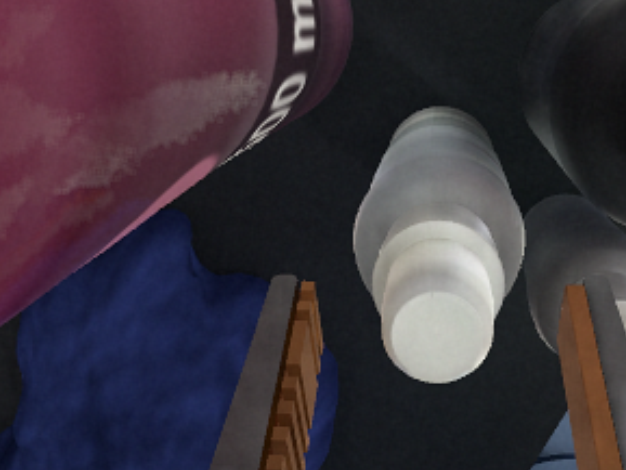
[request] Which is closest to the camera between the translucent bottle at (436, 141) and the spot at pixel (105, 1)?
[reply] Pretty sure it's the spot at pixel (105, 1).
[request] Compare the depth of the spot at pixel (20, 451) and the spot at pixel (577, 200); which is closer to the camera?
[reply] Looks like the spot at pixel (577, 200).
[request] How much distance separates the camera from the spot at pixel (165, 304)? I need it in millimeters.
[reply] About 256mm.
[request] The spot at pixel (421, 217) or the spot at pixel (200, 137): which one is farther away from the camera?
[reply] The farther one is the spot at pixel (421, 217).
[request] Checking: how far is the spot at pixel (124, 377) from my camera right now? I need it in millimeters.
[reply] Roughly 251mm from the viewpoint.
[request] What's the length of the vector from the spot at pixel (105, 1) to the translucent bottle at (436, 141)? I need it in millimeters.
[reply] Best guess: 113mm.
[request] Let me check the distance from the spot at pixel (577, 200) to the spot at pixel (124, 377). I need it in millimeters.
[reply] My estimate is 150mm.
